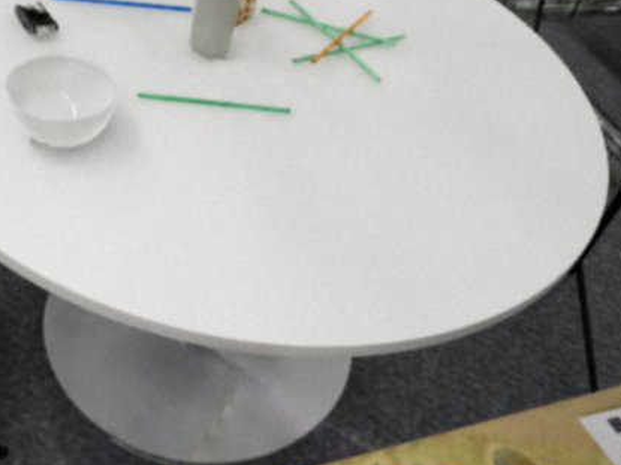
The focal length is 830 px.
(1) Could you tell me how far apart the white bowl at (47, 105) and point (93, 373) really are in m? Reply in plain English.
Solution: As the crow flies, the white bowl at (47, 105) to point (93, 373) is 0.75 m.
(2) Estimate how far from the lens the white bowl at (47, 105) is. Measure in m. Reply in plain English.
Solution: The depth of the white bowl at (47, 105) is 1.18 m.
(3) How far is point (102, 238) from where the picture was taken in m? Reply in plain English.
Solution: Relative to the camera, point (102, 238) sits at a depth of 1.04 m.
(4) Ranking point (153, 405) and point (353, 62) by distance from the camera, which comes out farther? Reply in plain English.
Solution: Comparing how far point (153, 405) and point (353, 62) are from the camera, the farther is point (153, 405).
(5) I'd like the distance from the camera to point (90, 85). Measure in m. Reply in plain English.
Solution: The distance between the lens and point (90, 85) is 1.18 m.
